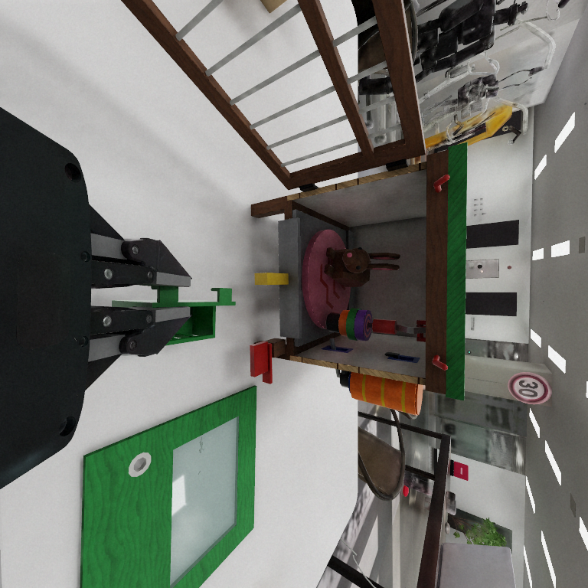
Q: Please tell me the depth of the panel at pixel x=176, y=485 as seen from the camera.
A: 23.1 centimetres, roughly.
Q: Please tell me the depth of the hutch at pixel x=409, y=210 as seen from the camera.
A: 33.0 centimetres, roughly.
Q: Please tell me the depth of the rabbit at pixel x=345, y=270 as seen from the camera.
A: 31.0 centimetres, roughly.
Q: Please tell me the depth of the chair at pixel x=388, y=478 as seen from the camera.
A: 136.3 centimetres, roughly.
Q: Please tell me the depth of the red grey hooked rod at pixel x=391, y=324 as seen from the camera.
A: 26.6 centimetres, roughly.
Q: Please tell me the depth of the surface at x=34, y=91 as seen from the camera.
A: 15.5 centimetres, roughly.
